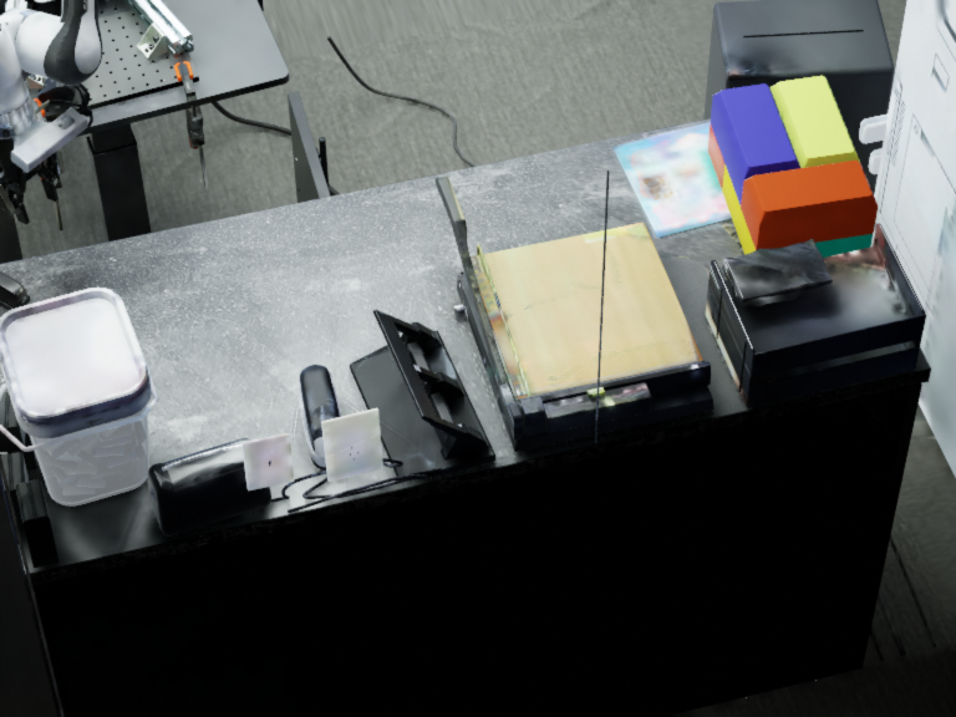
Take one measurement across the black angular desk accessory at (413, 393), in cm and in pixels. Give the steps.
Physical size ≈ 27.4 cm
Opposite edges: (378, 310), (449, 474)
Apparent size = √((449 − 378)² + (474 − 310)²) = 179 px
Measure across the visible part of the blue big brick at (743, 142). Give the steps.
Physical size ≈ 11.9 cm
Opposite edges: (720, 151), (785, 127)
Apparent size = √((785 − 720)² + (151 − 127)²) = 69 px
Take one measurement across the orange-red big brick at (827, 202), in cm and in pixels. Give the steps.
Physical size ≈ 20.9 cm
Opposite edges: (743, 215), (873, 195)
Apparent size = √((873 − 743)² + (215 − 195)²) = 132 px
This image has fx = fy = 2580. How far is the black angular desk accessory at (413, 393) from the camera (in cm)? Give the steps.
Depth = focal length × physical size ÷ apparent size = 2580 × 27.4 ÷ 179 = 394.9 cm
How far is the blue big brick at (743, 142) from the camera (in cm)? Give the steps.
Depth = focal length × physical size ÷ apparent size = 2580 × 11.9 ÷ 69 = 445.0 cm
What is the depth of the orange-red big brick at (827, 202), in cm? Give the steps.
Depth = focal length × physical size ÷ apparent size = 2580 × 20.9 ÷ 132 = 408.5 cm
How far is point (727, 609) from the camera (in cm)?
441.0
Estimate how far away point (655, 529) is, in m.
4.162
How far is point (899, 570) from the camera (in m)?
4.830
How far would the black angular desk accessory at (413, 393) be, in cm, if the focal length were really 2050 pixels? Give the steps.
Depth = focal length × physical size ÷ apparent size = 2050 × 27.4 ÷ 179 = 313.8 cm
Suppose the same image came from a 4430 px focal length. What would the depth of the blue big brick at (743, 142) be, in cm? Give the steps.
Depth = focal length × physical size ÷ apparent size = 4430 × 11.9 ÷ 69 = 764.0 cm
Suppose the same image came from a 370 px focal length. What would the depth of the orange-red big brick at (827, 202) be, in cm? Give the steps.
Depth = focal length × physical size ÷ apparent size = 370 × 20.9 ÷ 132 = 58.6 cm
